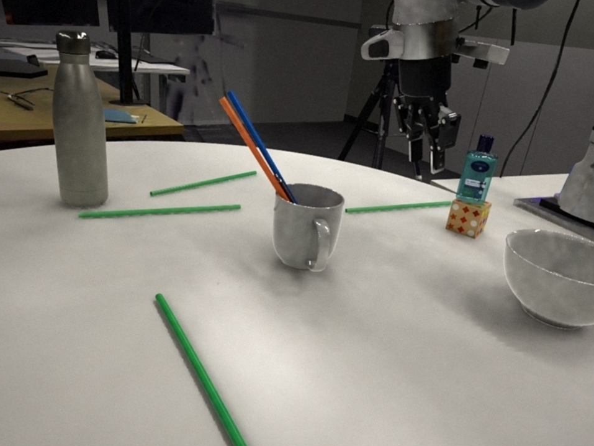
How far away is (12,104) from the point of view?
1306mm

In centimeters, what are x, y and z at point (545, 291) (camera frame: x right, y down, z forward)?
(28.0, 7.7, 51.9)

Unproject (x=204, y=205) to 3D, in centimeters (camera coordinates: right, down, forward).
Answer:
(-15.6, -2.9, 78.7)

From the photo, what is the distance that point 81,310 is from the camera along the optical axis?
0.486 m

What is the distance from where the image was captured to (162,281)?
55.5cm

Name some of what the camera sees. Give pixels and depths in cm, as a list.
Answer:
- grey bottle [84, 168]: 69.4 cm
- blue straw [260, 146]: 60.2 cm
- white mug [312, 245]: 58.4 cm
- white bowl [544, 289]: 51.9 cm
- green stick [364, 209]: 84.4 cm

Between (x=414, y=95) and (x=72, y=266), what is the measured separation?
1.670 feet

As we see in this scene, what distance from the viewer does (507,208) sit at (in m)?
0.976

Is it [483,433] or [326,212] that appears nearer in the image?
[483,433]

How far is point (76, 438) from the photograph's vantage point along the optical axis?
345mm

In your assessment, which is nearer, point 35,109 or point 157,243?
point 157,243

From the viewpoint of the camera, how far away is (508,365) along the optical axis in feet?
1.576

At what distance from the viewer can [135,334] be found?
46.0cm

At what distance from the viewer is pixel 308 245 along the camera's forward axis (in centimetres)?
58.4

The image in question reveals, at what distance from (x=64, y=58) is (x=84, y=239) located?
0.252 meters

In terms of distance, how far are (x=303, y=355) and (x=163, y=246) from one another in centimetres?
27.6

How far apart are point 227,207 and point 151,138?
2.017 ft

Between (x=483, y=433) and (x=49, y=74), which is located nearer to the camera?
(x=483, y=433)
